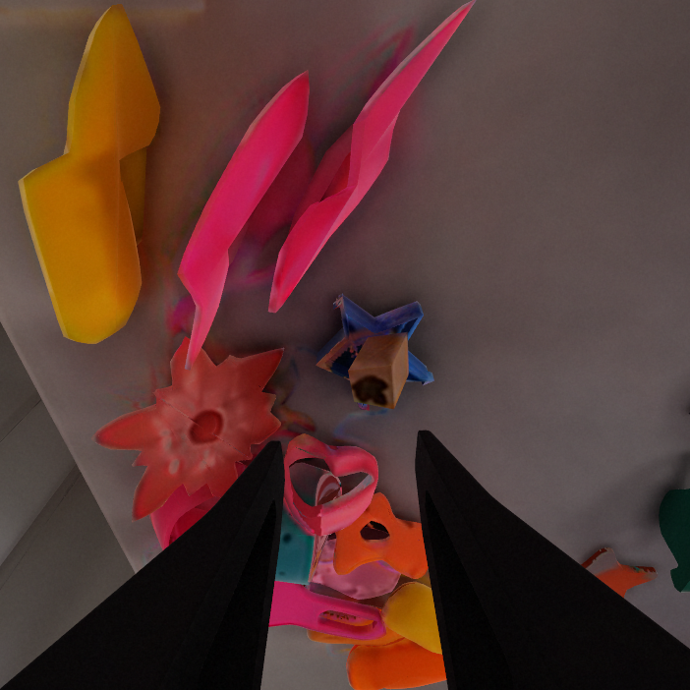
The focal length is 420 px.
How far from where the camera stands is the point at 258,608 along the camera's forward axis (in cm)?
9.1

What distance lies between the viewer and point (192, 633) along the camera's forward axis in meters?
0.054

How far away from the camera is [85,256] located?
0.114m

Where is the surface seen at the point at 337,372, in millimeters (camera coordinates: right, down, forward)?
(-3, 11, 163)

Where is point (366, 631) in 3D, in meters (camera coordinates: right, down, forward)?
(0.012, 0.169, 0.248)

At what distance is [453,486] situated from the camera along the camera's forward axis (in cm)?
8.1

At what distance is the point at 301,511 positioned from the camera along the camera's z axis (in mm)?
177

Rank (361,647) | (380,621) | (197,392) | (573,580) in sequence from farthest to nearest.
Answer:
(361,647) > (380,621) > (197,392) > (573,580)

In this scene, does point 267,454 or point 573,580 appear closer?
point 573,580

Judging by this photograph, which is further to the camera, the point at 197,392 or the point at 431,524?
the point at 197,392

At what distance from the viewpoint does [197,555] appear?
0.066m

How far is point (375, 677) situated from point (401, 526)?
12.5cm

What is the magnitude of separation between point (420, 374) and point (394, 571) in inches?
4.95

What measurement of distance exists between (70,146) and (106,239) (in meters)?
0.027

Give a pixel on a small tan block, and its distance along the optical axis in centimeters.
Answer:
(381, 364), 13.8 centimeters

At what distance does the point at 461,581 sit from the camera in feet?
0.299

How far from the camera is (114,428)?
135 millimetres

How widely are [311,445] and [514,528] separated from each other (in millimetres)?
124
